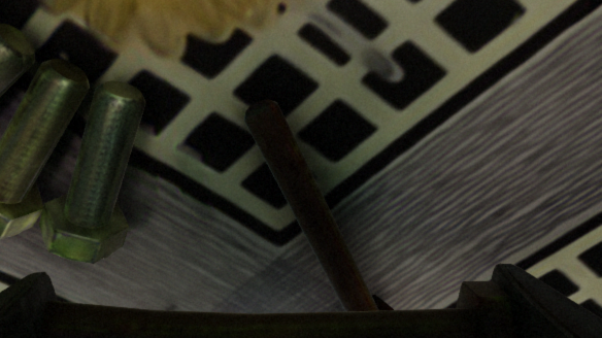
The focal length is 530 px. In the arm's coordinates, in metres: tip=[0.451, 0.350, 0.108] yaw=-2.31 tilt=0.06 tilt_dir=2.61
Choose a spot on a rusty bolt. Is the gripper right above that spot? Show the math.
Rusty bolt: at (297, 169)
Going straight down, the gripper lands at: (266, 153)
Offset right in the image ≈ 0.009 m
Offset up in the image ≈ 0.001 m
Image right, in the arm's axes = (cos(yaw), sin(yaw)) = (cos(-2.31), sin(-2.31)) = (-0.674, -0.739)
Image up, in the arm's axes = (-sin(yaw), cos(yaw)) = (0.739, -0.674)
Move = offset right * image right + offset up * image up = 0.009 * (-0.674, -0.739) + 0.001 * (0.739, -0.674) = (-0.005, -0.007) m
Goal = tip + move = (0.451, 0.350) + (-0.005, -0.007) = (0.446, 0.343) m
Length of the move = sqrt((-0.005)^2 + (-0.007)^2) = 0.009 m
Lined up (within 0.02 m)? 0.009 < 0.02, so yes
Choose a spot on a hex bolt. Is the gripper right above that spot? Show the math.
Hex bolt: at (93, 195)
Going straight down, the gripper lands at: (266, 153)
Offset right in the image ≈ -0.041 m
Offset up in the image ≈ -0.001 m
Image right, in the arm's axes = (cos(yaw), sin(yaw)) = (cos(-2.31), sin(-2.31)) = (-0.674, -0.739)
Image up, in the arm's axes = (-sin(yaw), cos(yaw)) = (0.739, -0.674)
Move = offset right * image right + offset up * image up = -0.041 * (-0.674, -0.739) + (-0.001) * (0.739, -0.674) = (0.027, 0.031) m
Goal = tip + move = (0.451, 0.350) + (0.027, 0.031) = (0.478, 0.381) m
Length of the move = sqrt(0.027^2 + 0.031^2) = 0.041 m
Lined up (within 0.02 m)? 0.041 >= 0.02, so no
